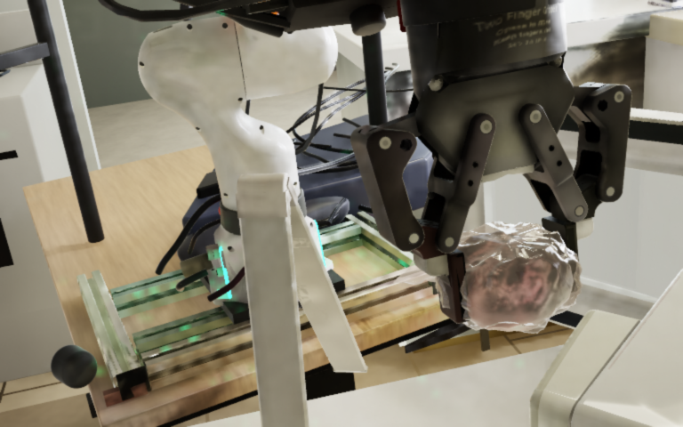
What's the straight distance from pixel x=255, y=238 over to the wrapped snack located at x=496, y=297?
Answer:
7.8in
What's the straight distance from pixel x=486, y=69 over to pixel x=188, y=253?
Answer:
36.2in
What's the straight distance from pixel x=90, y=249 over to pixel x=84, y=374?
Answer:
20.1in
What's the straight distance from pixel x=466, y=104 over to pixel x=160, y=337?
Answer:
31.4in
